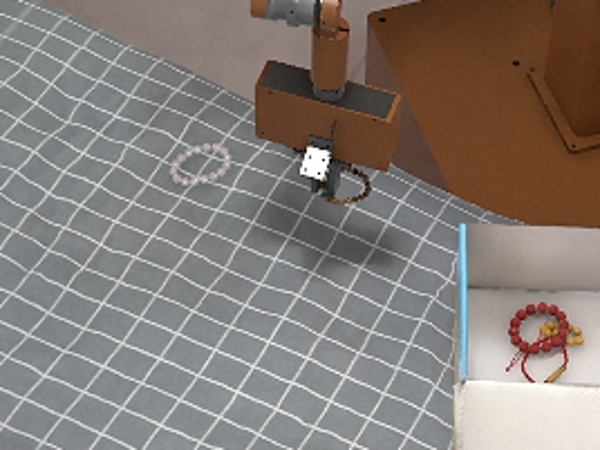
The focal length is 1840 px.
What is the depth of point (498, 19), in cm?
289.2
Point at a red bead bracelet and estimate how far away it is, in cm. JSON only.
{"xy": [558, 314], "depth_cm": 219.5}
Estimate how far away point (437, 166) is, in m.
2.695
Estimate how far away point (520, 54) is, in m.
2.847
